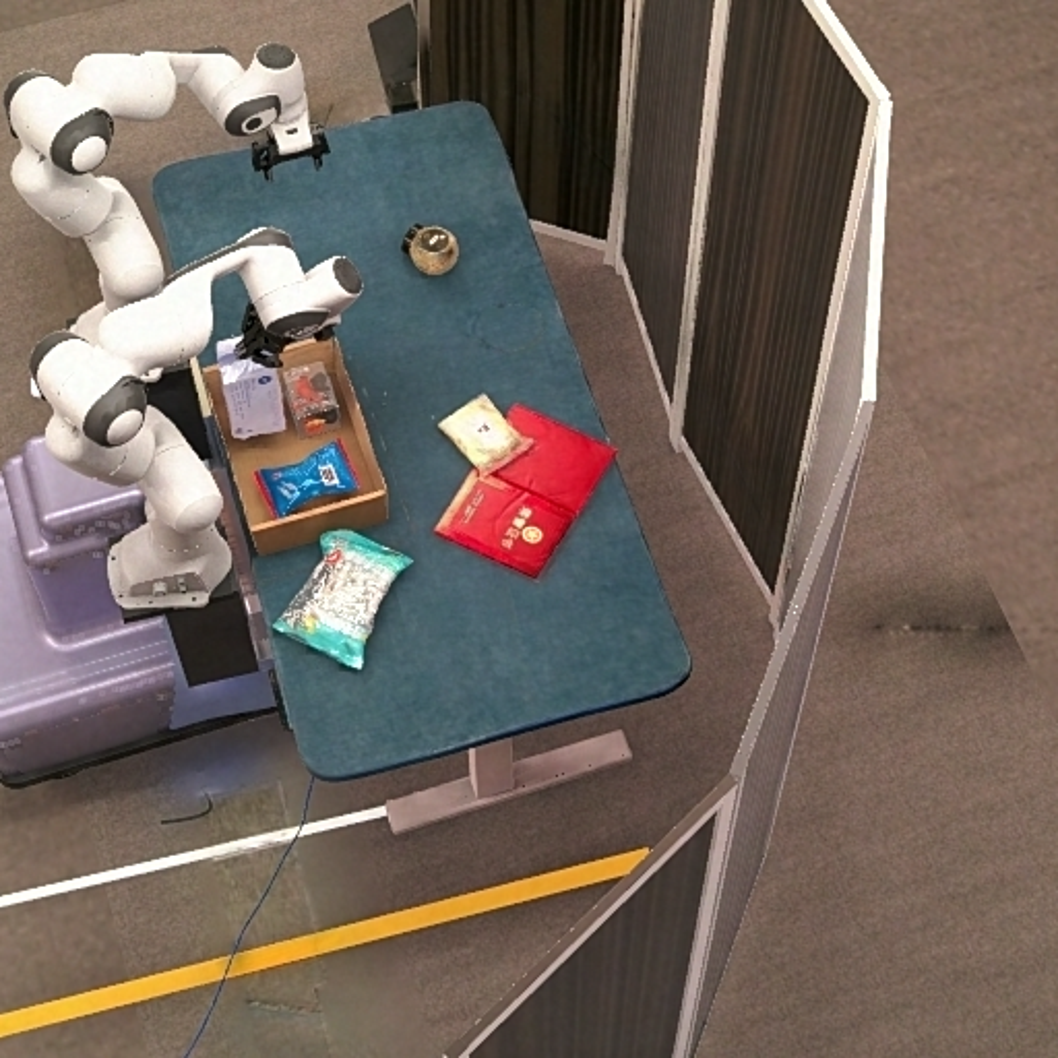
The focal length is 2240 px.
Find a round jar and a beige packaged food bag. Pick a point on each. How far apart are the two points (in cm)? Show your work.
Round jar: pixel (434, 257), depth ≈ 435.4 cm
Beige packaged food bag: pixel (488, 445), depth ≈ 418.4 cm
Difference across the image ≈ 38.8 cm
Depth difference = 435.4 - 418.4 = 17.0 cm
Total distance = √(difference across the image² + depth difference²) = √(38.8² + 17.0²) = 42.4 cm
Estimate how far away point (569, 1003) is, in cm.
293.0
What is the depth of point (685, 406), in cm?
489.6
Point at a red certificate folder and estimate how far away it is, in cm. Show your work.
Location: (525, 525)
Opposite edges: (494, 471), (574, 521)
Span in the image = √((574 - 494)² + (521 - 471)²) = 94 px
Real span ≈ 18.2 cm
Distance = focal length · real span / span in the image = 2240 · 18.2 / 94 = 433.7 cm
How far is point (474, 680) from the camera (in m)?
3.984
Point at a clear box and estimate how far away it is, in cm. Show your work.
Location: (313, 381)
Opposite edges: (301, 365), (322, 433)
Span in the image = √((322 - 301)² + (433 - 365)²) = 71 px
Real span ≈ 13.4 cm
Distance = focal length · real span / span in the image = 2240 · 13.4 / 71 = 422.8 cm
